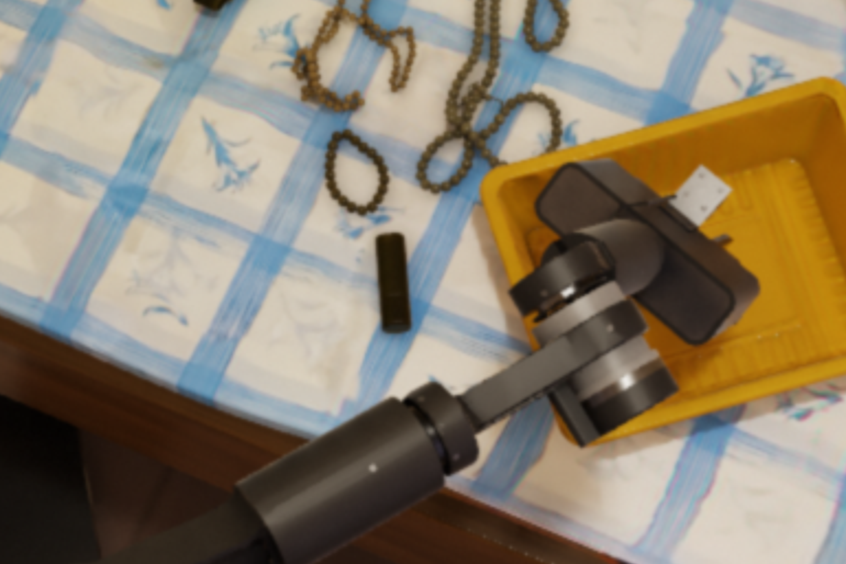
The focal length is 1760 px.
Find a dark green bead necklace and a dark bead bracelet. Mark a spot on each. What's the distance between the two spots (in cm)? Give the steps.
Dark green bead necklace: pixel (425, 156), depth ≈ 133.8 cm
Dark bead bracelet: pixel (337, 134), depth ≈ 134.6 cm
Offset in the image plane ≈ 6.9 cm
Depth offset = 134.6 − 133.8 = 0.8 cm
Distance = √(offset in the image plane² + depth offset²) = √(6.9² + 0.8²) = 6.9 cm
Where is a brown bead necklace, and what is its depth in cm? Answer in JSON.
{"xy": [306, 51], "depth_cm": 134.8}
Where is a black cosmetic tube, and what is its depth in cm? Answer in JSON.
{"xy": [396, 273], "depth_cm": 129.5}
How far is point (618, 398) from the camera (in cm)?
98.6
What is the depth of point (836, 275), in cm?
129.9
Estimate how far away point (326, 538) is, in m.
0.950
